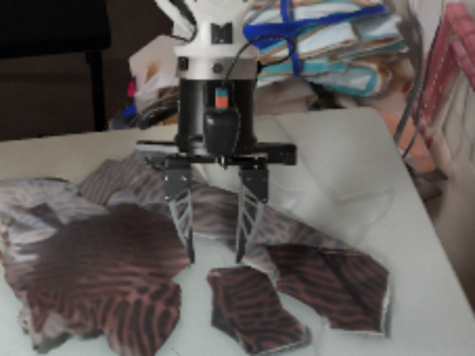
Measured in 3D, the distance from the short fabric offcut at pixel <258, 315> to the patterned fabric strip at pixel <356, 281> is 108 millimeters.
